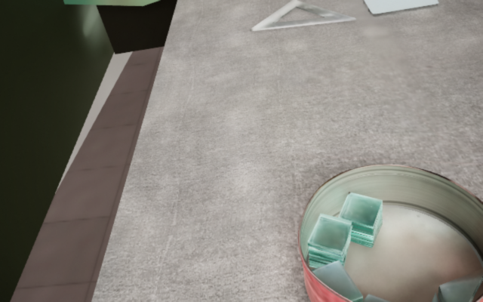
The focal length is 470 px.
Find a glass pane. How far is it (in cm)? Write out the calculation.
Position in the image: (463, 288)
Endpoints: (442, 298), (479, 283)
Apparent size = sqrt((479 - 442)^2 + (298 - 283)^2) = 40 px
True size: about 4.7 cm
Depth = focal length * true size / apparent size = 470 * 4.7 / 40 = 55.2 cm
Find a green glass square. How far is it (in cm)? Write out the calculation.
Position in the image: (334, 229)
Endpoints: (314, 227), (347, 237)
Apparent size = sqrt((347 - 314)^2 + (237 - 227)^2) = 34 px
True size: about 4.4 cm
Depth = focal length * true size / apparent size = 470 * 4.4 / 34 = 60.8 cm
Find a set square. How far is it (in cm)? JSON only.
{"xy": [268, 25], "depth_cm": 116.8}
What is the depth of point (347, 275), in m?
0.562
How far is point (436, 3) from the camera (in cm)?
110.3
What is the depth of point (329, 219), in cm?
61.3
